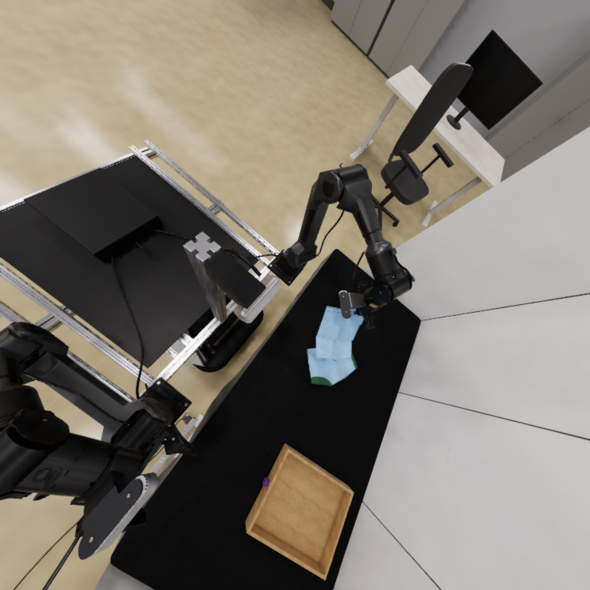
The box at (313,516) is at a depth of 58 centimeters.
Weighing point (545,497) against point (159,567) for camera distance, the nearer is point (545,497).
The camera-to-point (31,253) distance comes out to 54 centimeters.
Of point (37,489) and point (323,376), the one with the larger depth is point (323,376).
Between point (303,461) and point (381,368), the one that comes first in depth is point (303,461).
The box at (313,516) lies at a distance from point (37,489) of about 70 centimeters.
